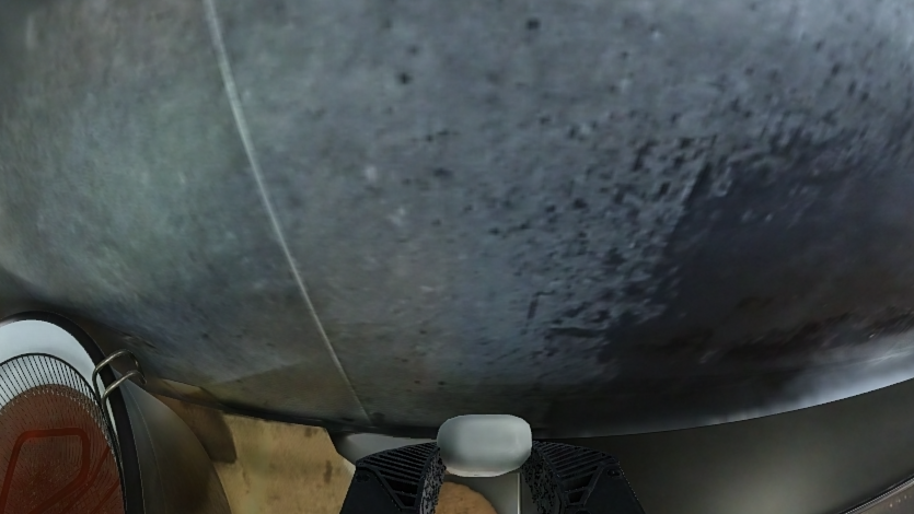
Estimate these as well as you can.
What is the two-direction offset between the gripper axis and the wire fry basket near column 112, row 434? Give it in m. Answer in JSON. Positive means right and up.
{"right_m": -0.28, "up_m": -0.06}
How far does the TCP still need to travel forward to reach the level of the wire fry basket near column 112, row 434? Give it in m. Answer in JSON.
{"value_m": 0.04}
